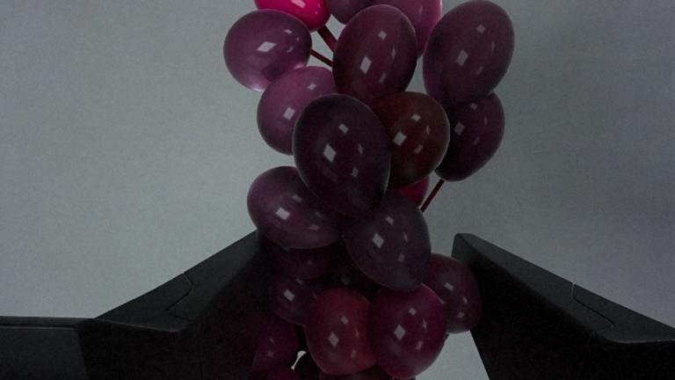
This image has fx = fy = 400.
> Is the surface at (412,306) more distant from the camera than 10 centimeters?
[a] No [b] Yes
a
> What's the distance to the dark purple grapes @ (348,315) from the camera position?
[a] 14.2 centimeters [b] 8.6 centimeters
b
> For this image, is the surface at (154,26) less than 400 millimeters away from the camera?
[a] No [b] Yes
b
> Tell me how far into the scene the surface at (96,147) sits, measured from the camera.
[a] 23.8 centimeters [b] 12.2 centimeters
a
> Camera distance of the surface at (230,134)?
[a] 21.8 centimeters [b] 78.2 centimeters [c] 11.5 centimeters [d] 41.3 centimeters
a
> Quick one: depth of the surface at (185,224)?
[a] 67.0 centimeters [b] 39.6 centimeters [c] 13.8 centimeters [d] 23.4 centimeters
d
